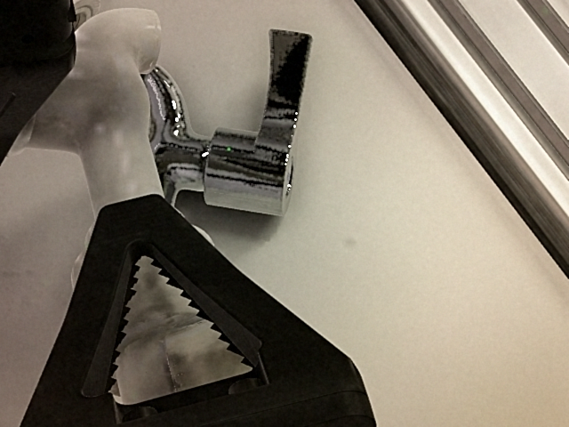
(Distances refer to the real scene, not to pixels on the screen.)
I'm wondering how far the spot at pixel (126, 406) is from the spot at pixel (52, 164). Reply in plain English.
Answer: The distance separating the spot at pixel (52, 164) and the spot at pixel (126, 406) is roughly 0.247m.
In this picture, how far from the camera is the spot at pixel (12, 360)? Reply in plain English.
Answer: Looking through the camera, the spot at pixel (12, 360) is about 0.471m away.
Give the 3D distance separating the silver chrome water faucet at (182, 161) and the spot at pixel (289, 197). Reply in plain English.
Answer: A straight line from the silver chrome water faucet at (182, 161) to the spot at pixel (289, 197) would be 0.042m long.
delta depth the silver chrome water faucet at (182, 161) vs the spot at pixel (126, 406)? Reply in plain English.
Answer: Subtracting the depth of the spot at pixel (126, 406) from that of the silver chrome water faucet at (182, 161) gives 0.216m.
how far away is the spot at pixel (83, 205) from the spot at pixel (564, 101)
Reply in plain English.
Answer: Taking depth into account, the spot at pixel (564, 101) and the spot at pixel (83, 205) are 0.185m apart.
